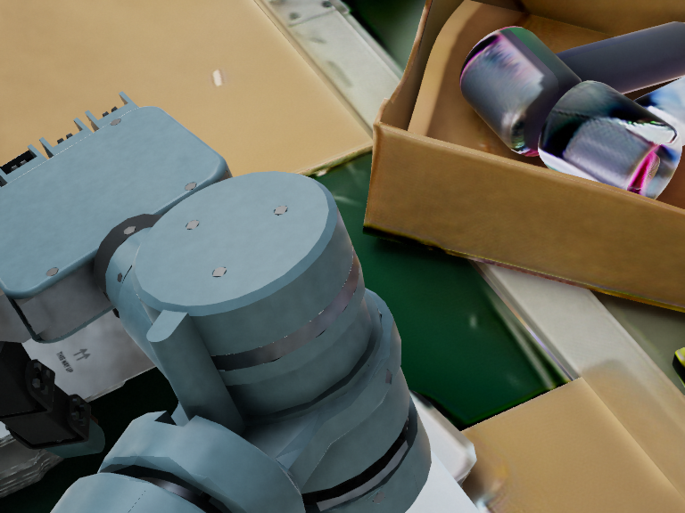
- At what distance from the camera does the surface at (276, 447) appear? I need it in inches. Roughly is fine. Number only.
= 15
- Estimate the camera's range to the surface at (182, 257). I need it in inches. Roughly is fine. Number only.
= 15
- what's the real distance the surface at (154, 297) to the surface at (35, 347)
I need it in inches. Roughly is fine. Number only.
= 13
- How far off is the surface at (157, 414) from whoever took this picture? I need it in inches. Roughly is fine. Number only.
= 15
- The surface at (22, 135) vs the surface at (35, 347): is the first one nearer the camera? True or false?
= false
